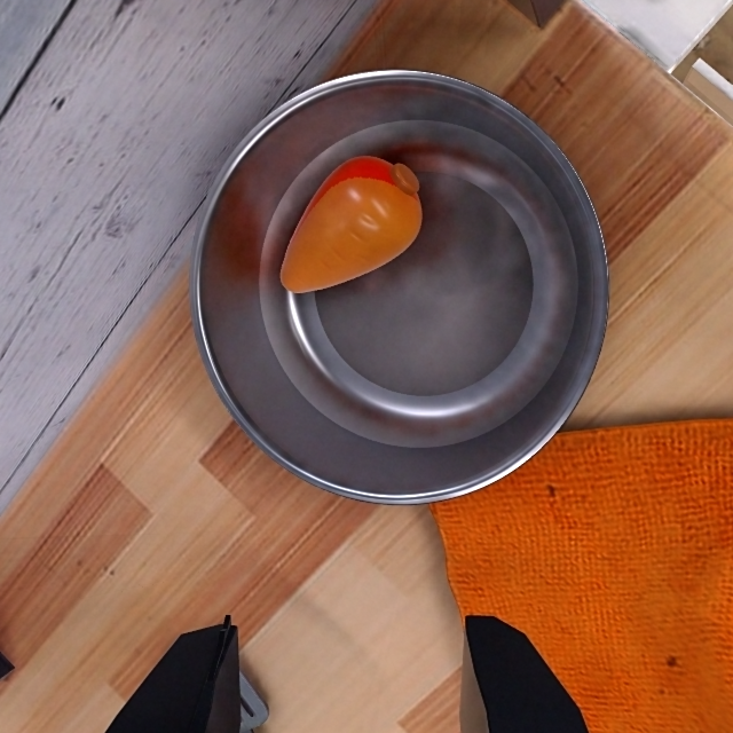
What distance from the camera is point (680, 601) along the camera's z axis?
0.797 feet

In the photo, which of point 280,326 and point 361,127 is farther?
point 280,326

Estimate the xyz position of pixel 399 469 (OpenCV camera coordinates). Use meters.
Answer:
(0.010, 0.032, 0.241)

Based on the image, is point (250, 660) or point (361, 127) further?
point (250, 660)

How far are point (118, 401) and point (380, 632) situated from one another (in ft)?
0.43

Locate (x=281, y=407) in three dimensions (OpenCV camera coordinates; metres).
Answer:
(-0.027, 0.013, 0.251)

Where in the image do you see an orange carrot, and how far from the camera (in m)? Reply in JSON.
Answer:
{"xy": [348, 213], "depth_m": 0.229}

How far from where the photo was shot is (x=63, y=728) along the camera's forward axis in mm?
338

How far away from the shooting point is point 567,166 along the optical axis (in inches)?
7.80

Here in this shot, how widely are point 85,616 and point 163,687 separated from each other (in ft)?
0.72

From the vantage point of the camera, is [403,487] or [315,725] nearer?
[403,487]

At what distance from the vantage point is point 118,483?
31.0cm

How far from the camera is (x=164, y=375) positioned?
0.972ft

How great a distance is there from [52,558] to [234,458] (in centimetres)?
9.8

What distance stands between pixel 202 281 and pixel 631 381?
0.449 feet

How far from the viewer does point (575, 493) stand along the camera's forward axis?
0.25m

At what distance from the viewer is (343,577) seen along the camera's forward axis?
288mm

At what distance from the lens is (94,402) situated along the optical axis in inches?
12.09
